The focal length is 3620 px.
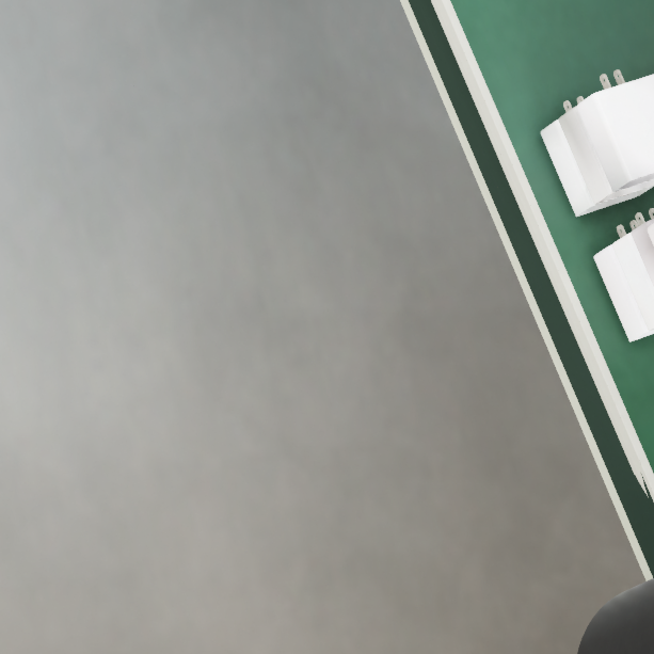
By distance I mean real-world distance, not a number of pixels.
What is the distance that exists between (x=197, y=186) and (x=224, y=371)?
16.7 cm

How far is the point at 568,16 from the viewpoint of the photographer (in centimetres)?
243.5

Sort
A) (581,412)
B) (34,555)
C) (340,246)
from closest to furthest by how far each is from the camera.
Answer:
(581,412)
(34,555)
(340,246)

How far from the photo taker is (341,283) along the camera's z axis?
3161mm

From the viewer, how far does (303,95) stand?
125.93 inches

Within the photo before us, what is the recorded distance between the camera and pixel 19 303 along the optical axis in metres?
3.030

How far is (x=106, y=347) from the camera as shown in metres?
3.051

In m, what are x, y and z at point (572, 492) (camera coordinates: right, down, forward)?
(0.216, 0.146, 3.195)

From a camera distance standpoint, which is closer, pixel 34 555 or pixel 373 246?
pixel 34 555

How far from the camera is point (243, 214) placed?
3.140m

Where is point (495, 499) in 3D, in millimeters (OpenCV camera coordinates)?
(147, 151, 3162)

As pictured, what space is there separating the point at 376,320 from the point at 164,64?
0.950 ft

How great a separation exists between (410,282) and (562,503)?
0.236 meters

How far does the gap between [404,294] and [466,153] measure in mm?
748

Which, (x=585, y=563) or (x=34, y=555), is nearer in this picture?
(x=34, y=555)

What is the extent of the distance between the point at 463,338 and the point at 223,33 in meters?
0.342

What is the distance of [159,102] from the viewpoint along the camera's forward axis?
3138 mm

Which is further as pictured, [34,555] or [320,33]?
[320,33]

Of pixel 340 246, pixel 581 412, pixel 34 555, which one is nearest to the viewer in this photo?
pixel 581 412

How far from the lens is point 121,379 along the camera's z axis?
3048 mm

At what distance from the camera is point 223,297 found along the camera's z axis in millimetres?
3110

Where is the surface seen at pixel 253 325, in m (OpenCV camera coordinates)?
(-0.063, -0.001, 3.113)

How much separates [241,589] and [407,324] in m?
0.296
